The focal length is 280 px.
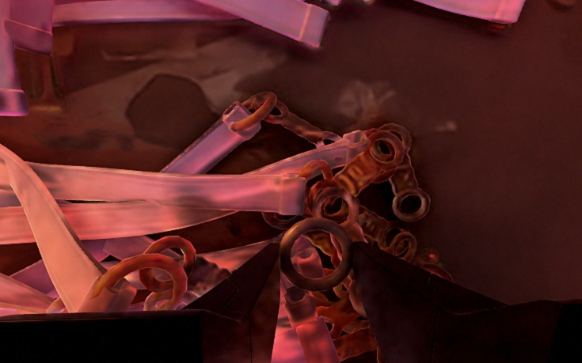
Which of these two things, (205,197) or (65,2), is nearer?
(205,197)

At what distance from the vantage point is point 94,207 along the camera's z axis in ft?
0.41

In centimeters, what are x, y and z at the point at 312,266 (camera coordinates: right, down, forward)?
(1.0, 4.1, 13.3)

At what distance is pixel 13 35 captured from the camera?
0.417 feet

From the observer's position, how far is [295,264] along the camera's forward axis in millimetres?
133

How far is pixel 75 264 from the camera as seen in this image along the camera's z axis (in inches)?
3.85

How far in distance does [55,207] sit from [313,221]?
104 millimetres

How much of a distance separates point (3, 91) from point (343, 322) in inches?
7.11

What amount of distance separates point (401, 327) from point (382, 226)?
94mm

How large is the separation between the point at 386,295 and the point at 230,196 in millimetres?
75

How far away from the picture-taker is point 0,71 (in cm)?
12.4

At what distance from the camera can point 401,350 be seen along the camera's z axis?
6.9 centimetres

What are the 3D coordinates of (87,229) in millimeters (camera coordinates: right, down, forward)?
(-93, 22, 128)

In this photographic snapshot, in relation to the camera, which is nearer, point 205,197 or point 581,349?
point 581,349

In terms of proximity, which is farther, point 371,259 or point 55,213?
point 55,213

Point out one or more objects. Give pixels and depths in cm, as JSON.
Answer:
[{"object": "double-ring connector", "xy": [403, 173], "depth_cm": 14.9}, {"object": "metal ring", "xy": [347, 240], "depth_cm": 10.2}]

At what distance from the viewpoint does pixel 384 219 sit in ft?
0.52

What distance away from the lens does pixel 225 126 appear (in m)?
0.14
